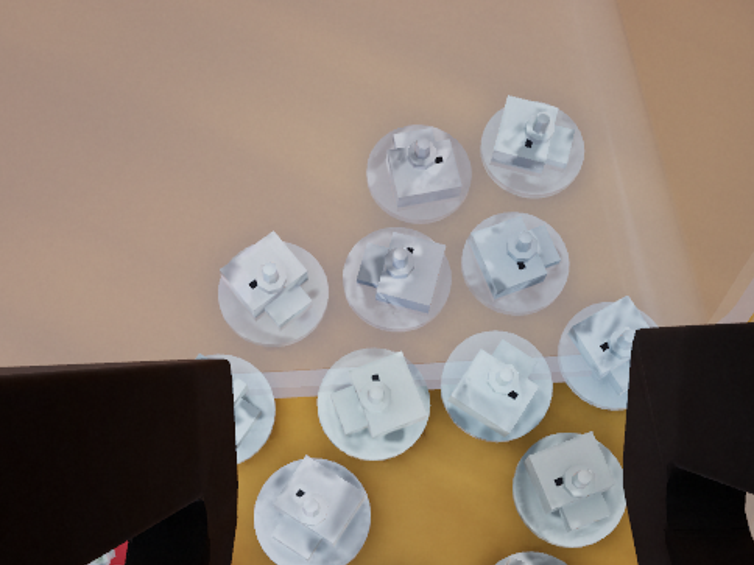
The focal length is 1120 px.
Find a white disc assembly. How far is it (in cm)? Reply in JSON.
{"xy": [301, 515], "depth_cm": 29.9}
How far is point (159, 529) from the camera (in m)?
0.083
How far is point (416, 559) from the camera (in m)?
0.314
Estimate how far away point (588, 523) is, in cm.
31.1
